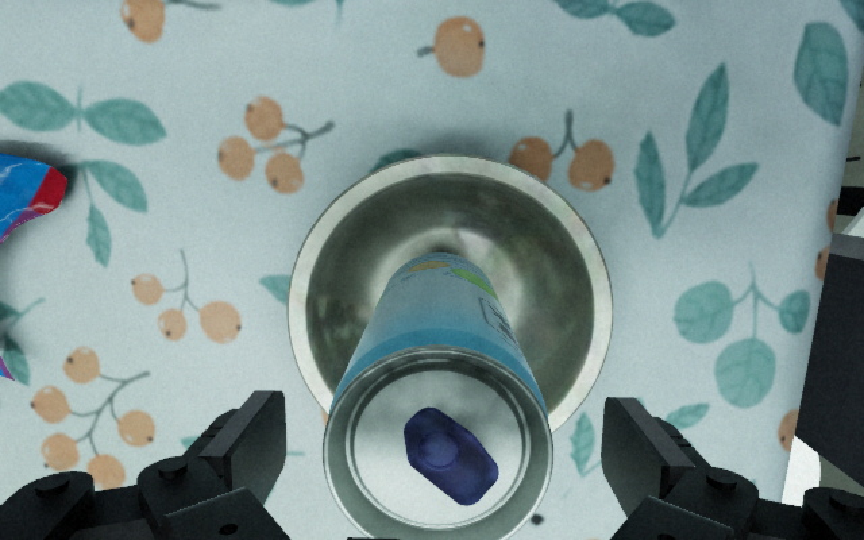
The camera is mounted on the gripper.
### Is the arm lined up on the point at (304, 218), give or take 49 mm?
No.

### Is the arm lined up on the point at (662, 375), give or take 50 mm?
No.

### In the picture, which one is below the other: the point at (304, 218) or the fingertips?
In the picture, the fingertips are below the point at (304, 218).

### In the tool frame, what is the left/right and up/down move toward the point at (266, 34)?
Slide 81 mm left and 131 mm up.

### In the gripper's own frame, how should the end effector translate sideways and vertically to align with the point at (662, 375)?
Move 111 mm right and 34 mm down.

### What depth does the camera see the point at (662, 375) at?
Maybe 274 mm.

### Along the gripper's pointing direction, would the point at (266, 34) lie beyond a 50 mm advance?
Yes.

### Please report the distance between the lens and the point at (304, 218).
264 mm, roughly.

